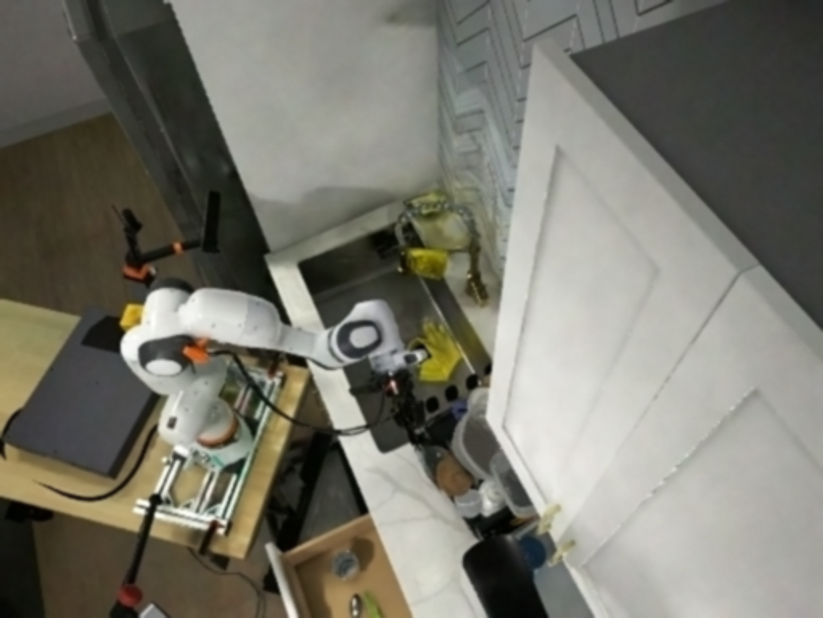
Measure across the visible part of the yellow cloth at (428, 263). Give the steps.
Physical size: about 10.0 cm
Edge pixels: (411, 263), (446, 264)
Size in the image = sqrt((446 - 411)^2 + (264 - 263)^2) = 35 px
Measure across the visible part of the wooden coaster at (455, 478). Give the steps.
Physical size: about 9.2 cm
Edge pixels: (440, 462), (463, 493)
Size in the image = sqrt((463 - 440)^2 + (493 - 462)^2) = 39 px
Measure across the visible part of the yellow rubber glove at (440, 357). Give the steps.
Physical size: about 17.5 cm
Edge pixels: (438, 331), (442, 381)
Size in the image = sqrt((442 - 438)^2 + (381 - 331)^2) = 50 px
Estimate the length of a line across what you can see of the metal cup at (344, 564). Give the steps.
Physical size: about 8.2 cm
Edge pixels: (335, 555), (357, 577)
Size in the image = sqrt((357 - 335)^2 + (577 - 555)^2) = 31 px
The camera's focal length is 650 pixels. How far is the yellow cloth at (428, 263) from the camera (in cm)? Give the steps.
Depth = focal length * physical size / size in the image = 650 * 10.0 / 35 = 185.7 cm
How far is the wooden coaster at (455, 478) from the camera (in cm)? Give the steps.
Depth = focal length * physical size / size in the image = 650 * 9.2 / 39 = 153.3 cm
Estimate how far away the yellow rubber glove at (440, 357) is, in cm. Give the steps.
Depth = focal length * physical size / size in the image = 650 * 17.5 / 50 = 227.5 cm
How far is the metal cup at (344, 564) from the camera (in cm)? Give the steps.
Depth = focal length * physical size / size in the image = 650 * 8.2 / 31 = 171.9 cm
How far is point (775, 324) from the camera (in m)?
0.450
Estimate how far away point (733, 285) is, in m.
0.476
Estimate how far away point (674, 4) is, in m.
0.882
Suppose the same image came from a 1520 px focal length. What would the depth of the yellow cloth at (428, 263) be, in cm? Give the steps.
Depth = focal length * physical size / size in the image = 1520 * 10.0 / 35 = 434.3 cm
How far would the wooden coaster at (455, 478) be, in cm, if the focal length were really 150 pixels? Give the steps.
Depth = focal length * physical size / size in the image = 150 * 9.2 / 39 = 35.4 cm
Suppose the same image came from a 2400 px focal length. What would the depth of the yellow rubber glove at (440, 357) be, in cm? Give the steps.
Depth = focal length * physical size / size in the image = 2400 * 17.5 / 50 = 840.0 cm
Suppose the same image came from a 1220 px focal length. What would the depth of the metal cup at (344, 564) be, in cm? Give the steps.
Depth = focal length * physical size / size in the image = 1220 * 8.2 / 31 = 322.7 cm
